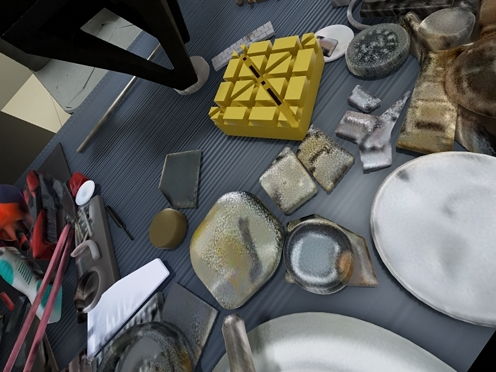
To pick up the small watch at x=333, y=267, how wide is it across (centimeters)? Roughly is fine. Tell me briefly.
Roughly 3 centimetres.

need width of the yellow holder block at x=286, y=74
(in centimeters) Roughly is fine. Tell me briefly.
About 5 centimetres.

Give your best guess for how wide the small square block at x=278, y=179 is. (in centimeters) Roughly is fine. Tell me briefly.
About 2 centimetres.

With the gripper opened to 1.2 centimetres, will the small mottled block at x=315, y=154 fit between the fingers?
no

